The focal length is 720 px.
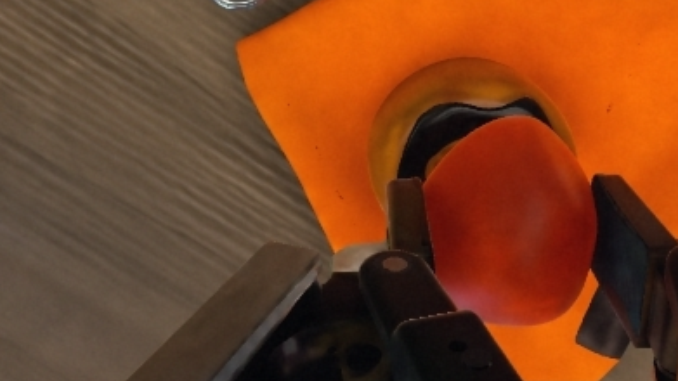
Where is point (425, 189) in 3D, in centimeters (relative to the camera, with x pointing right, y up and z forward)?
(2.0, 0.0, 16.5)

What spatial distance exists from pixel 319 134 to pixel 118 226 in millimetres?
85

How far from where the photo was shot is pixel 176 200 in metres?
0.255

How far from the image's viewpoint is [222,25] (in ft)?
0.750

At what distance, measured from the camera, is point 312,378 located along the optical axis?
0.113m

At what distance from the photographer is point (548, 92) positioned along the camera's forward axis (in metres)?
0.220

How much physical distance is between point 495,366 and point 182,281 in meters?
0.193

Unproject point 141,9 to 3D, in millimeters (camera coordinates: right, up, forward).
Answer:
(-62, 58, 228)

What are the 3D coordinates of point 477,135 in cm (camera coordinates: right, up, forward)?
(3.1, 1.2, 15.8)

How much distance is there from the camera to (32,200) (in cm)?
25.8

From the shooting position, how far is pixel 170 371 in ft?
0.307

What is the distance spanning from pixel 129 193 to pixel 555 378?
0.162m

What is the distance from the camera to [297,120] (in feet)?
0.733

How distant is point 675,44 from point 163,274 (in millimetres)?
188

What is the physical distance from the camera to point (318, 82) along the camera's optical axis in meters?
0.221

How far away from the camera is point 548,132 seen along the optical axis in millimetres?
159

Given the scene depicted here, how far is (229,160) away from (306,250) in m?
0.131
